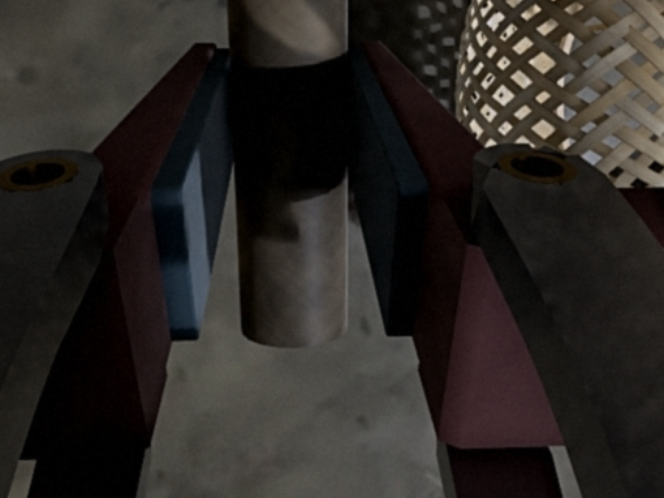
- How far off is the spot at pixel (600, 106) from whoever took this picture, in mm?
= 250
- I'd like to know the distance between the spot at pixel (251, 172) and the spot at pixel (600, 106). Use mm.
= 208
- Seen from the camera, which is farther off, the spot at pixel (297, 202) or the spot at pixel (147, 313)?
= spot at pixel (297, 202)
